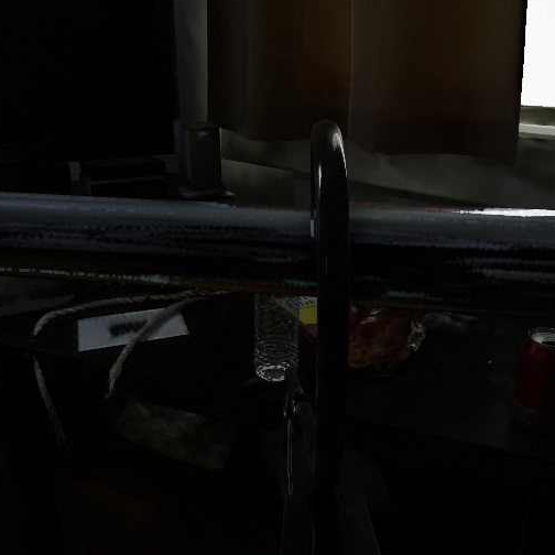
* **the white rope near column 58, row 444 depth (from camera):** 90.5 centimeters
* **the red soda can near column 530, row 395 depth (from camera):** 74.3 centimeters
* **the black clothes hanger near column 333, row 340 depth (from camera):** 10.9 centimeters
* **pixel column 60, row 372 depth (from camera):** 95.7 centimeters
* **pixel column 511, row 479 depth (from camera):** 73.2 centimeters
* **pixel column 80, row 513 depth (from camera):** 124.5 centimeters
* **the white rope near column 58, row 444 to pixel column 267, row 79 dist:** 94.3 centimeters
